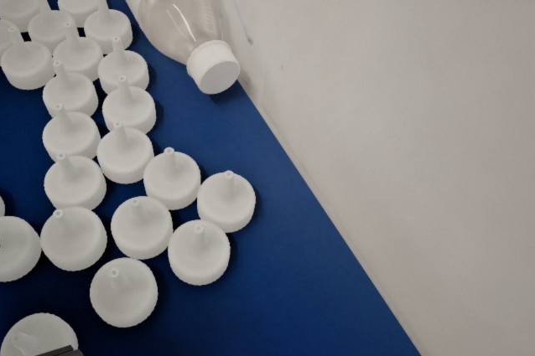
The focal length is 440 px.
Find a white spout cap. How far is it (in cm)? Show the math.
Position in the image: (69, 249)
Opposite edges: (53, 264), (94, 212)
Size in the image = √((94 - 53)² + (264 - 212)²) = 66 px
Real size ≈ 3.3 cm
Depth = focal length · real size / size in the image = 440 · 3.3 / 66 = 22.0 cm
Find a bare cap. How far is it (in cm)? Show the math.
Position in the image: (197, 248)
Opposite edges: (194, 284), (203, 220)
Size in the image = √((203 - 194)² + (284 - 220)²) = 65 px
Real size ≈ 3.4 cm
Depth = focal length · real size / size in the image = 440 · 3.4 / 65 = 23.0 cm
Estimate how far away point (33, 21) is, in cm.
31.1
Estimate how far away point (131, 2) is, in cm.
29.6
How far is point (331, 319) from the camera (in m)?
0.23
